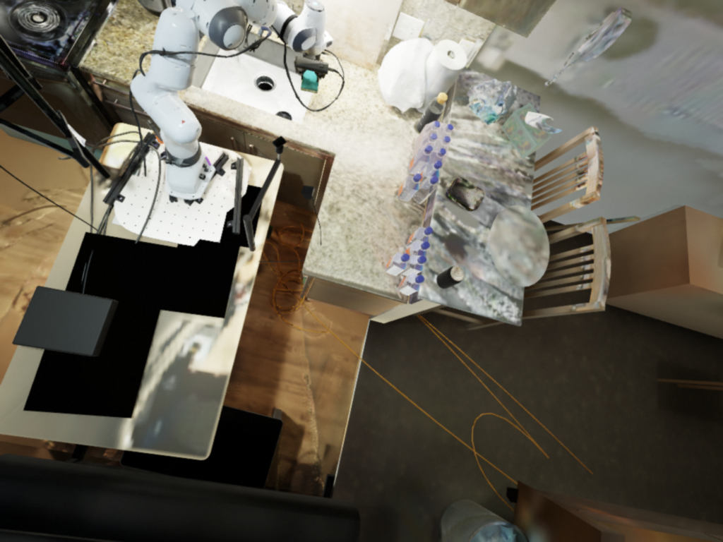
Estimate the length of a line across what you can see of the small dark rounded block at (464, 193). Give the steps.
Real size ≈ 15.2 cm
Edges: (450, 184), (480, 203)
Apparent size = √((480 − 450)² + (203 − 184)²) = 36 px
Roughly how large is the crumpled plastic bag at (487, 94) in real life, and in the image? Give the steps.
Real size ≈ 20.4 cm
Edges: (473, 83), (508, 110)
Apparent size = √((508 − 473)² + (110 − 83)²) = 44 px
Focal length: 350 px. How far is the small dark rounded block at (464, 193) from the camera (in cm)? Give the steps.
Depth = focal length × real size ÷ apparent size = 350 × 15.2 ÷ 36 = 147.8 cm
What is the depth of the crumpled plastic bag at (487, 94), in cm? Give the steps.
Depth = focal length × real size ÷ apparent size = 350 × 20.4 ÷ 44 = 162.3 cm
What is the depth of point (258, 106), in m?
1.720
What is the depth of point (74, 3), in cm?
140.9
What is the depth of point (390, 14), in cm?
150.5
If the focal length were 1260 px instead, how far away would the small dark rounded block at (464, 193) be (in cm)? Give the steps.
Depth = focal length × real size ÷ apparent size = 1260 × 15.2 ÷ 36 = 532.0 cm
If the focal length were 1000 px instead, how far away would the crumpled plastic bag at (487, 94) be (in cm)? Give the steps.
Depth = focal length × real size ÷ apparent size = 1000 × 20.4 ÷ 44 = 463.6 cm
